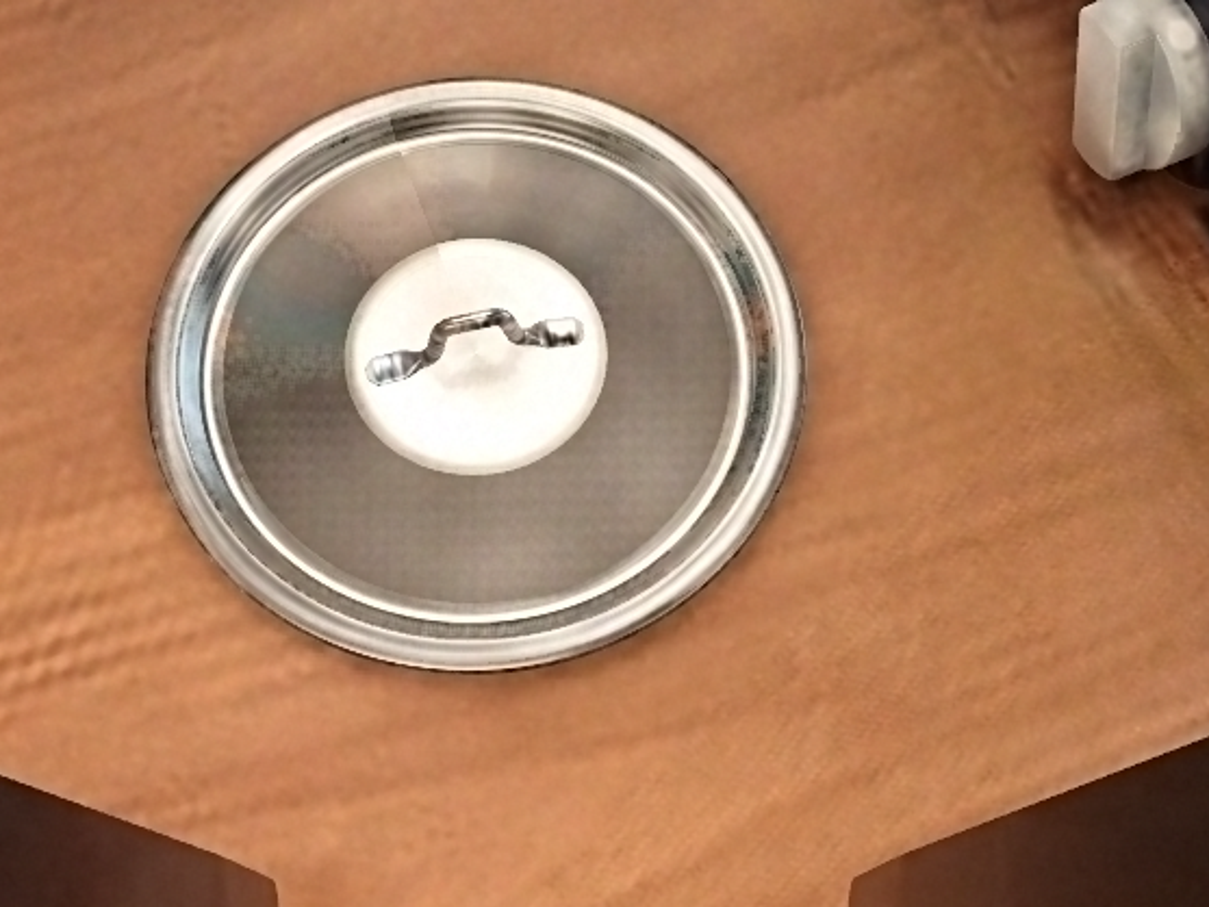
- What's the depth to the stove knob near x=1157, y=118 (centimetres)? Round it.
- ~28cm
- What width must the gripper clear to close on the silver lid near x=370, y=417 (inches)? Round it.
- ~4in
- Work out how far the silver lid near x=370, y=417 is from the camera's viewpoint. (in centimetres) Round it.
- ~28cm
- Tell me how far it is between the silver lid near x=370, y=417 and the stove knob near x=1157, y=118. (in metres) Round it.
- ~0.13m
